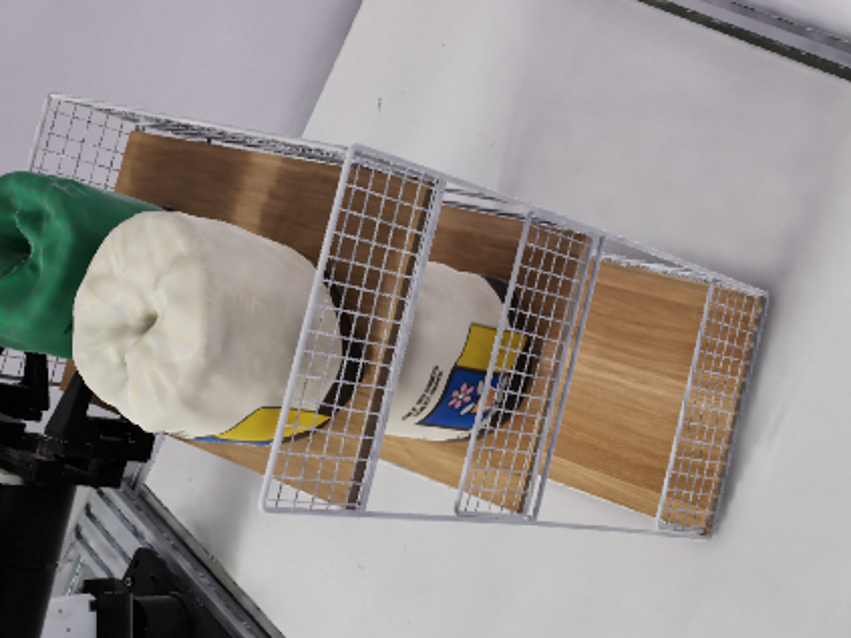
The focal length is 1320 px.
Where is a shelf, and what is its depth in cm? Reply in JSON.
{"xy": [664, 441], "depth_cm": 105.7}
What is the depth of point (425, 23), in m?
1.356
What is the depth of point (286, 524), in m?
1.335
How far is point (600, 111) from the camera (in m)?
1.185
